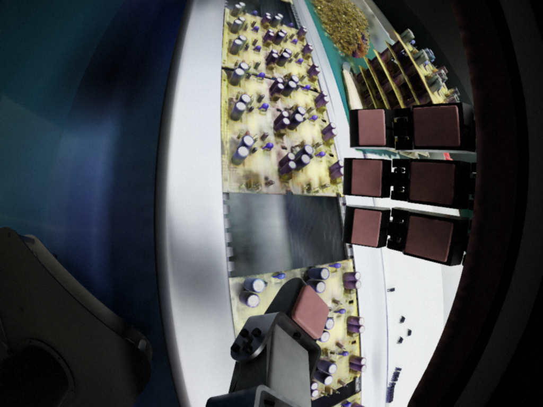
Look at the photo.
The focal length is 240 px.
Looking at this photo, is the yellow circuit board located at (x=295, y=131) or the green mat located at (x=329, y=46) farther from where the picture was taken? the green mat
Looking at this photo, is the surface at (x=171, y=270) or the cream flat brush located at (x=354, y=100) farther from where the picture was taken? the cream flat brush located at (x=354, y=100)
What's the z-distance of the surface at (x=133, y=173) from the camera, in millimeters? approximately 915 mm
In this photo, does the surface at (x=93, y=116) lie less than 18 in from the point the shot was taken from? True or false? false
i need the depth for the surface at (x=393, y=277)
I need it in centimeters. approximately 27.6 cm
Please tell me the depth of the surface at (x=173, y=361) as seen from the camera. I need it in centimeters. approximately 14.9 cm
